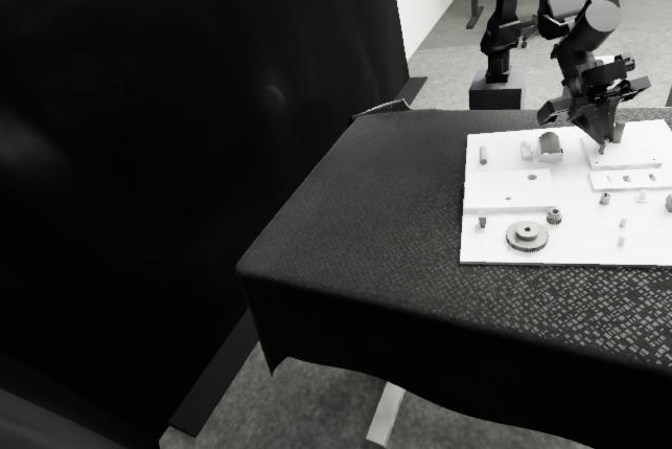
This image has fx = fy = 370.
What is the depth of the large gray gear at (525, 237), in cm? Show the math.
Physical size ≈ 6.2 cm
Edge pixels: (506, 237), (548, 237)
Size in the image = 548 - 506 = 42 px
Depth = focal length · physical size / size in the image = 370 · 6.2 / 42 = 54.6 cm
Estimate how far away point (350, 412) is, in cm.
122.7
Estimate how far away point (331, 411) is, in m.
1.24
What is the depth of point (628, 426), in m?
0.51
